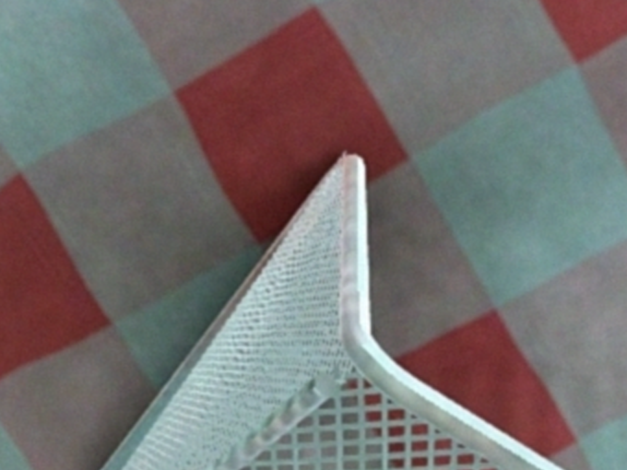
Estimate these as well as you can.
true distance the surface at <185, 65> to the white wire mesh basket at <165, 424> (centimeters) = 8
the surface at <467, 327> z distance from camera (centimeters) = 28
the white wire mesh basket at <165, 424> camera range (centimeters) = 28
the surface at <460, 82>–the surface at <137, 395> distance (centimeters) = 11
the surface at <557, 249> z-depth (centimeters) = 28
